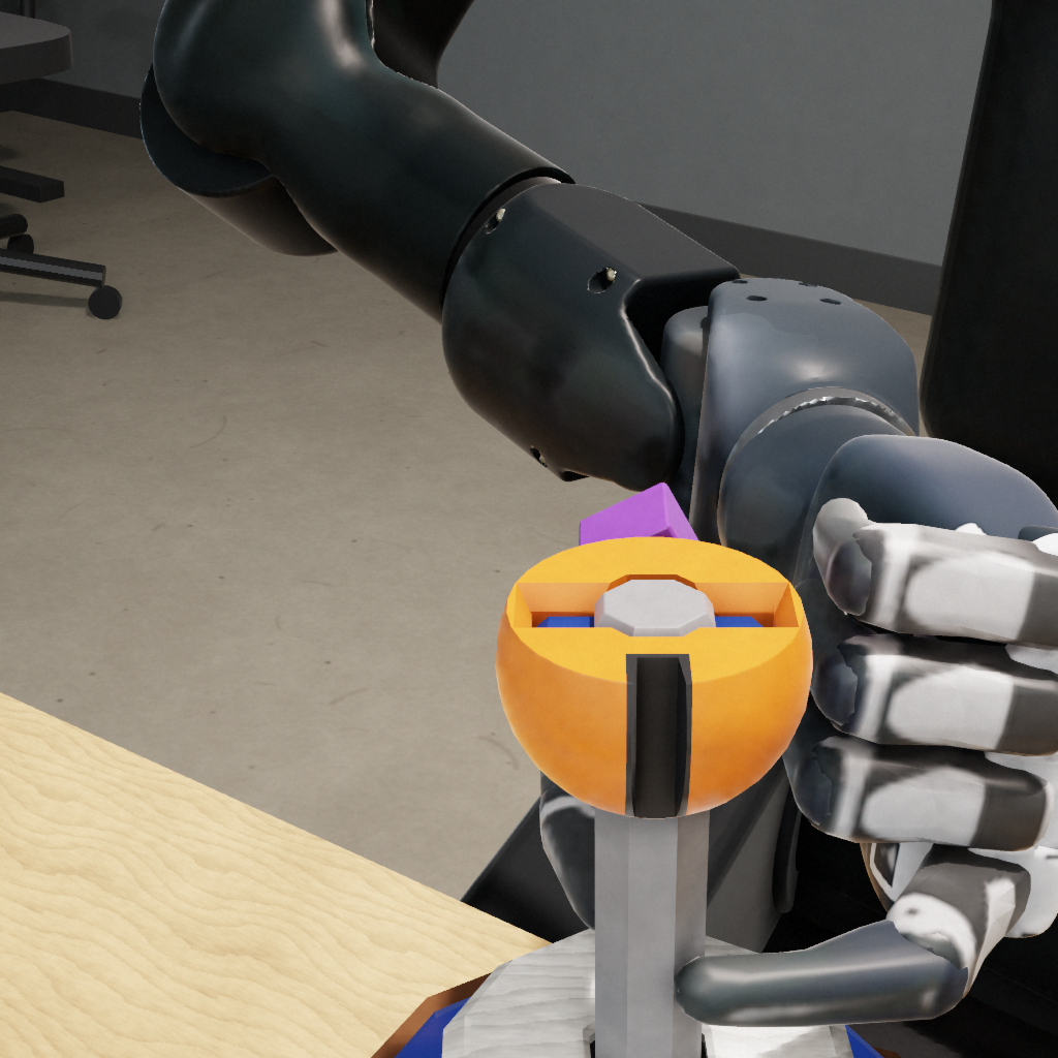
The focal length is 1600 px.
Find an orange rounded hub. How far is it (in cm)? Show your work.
Position in the image: (686, 709)
Endpoints: (497, 677), (811, 677)
Size in pixels = 811 - 497 = 314 px
Physical size ~ 4.6 cm
Distance = focal length * physical size / size in pixels = 1600 * 4.6 / 314 = 23.4 cm
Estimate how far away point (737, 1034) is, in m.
0.279
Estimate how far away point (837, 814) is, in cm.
27.8
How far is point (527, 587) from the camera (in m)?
0.245
